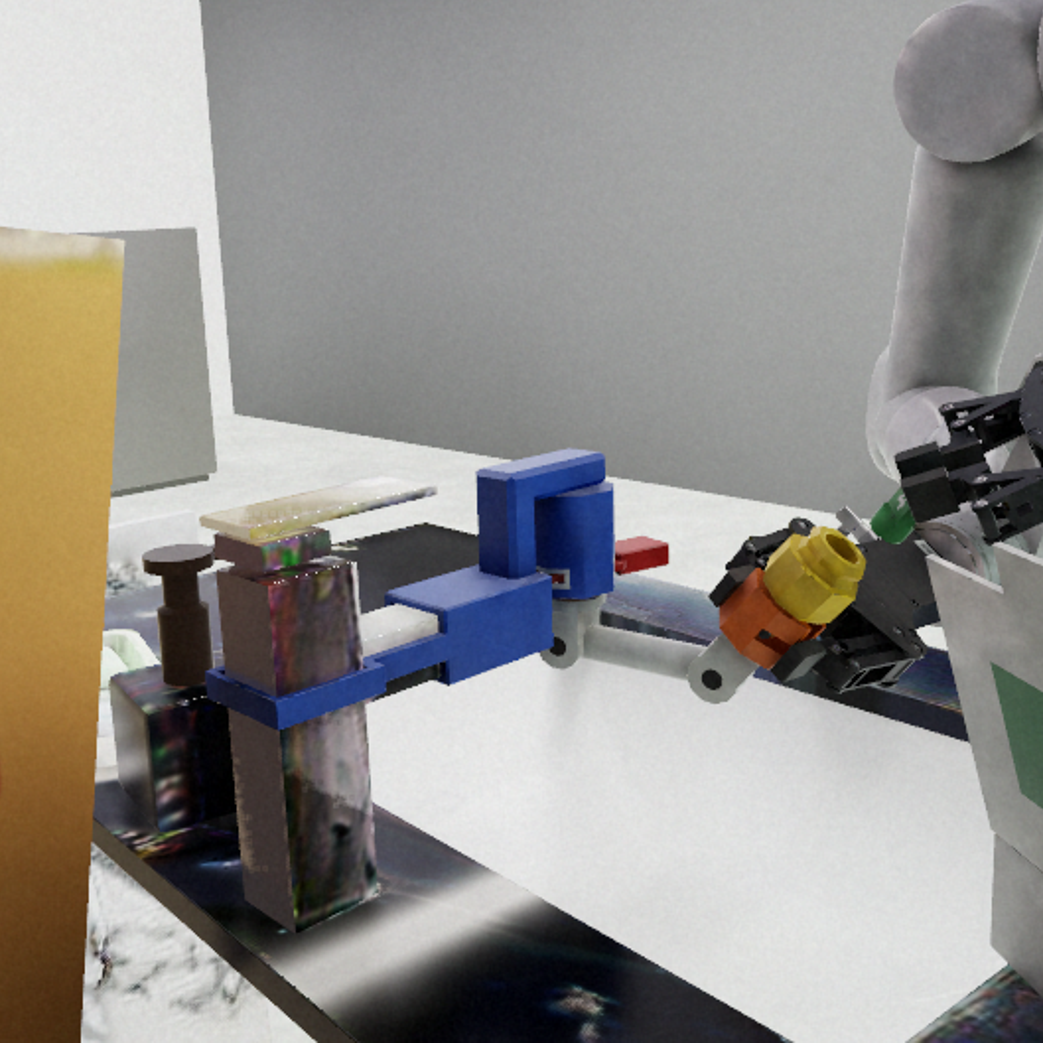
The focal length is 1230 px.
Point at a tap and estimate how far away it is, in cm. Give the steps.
Location: (294, 570)
Endpoints: (311, 491), (351, 672)
Apparent size = sqrt((351 - 311)**2 + (672 - 491)**2) = 185 px
True size ~ 8.0 cm
Depth = focal length * true size / apparent size = 1230 * 8.0 / 185 = 53.2 cm
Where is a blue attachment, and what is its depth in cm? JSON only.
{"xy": [515, 531], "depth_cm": 57.3}
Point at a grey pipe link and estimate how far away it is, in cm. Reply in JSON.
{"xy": [742, 653], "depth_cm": 55.8}
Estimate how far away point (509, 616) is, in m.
0.564
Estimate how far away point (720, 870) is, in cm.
78.6
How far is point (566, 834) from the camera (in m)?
0.827
